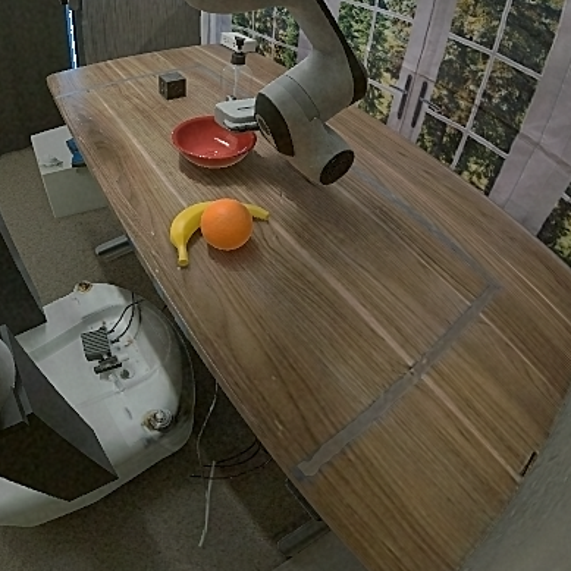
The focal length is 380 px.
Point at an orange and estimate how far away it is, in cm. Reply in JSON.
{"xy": [232, 219], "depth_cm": 52.3}
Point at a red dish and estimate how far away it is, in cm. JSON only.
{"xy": [201, 131], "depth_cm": 76.0}
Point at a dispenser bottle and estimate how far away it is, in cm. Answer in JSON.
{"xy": [232, 77], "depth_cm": 73.5}
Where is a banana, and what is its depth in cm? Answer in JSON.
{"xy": [185, 223], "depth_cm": 55.8}
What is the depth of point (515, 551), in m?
0.214
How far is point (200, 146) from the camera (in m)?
0.752
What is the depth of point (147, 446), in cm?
82.0
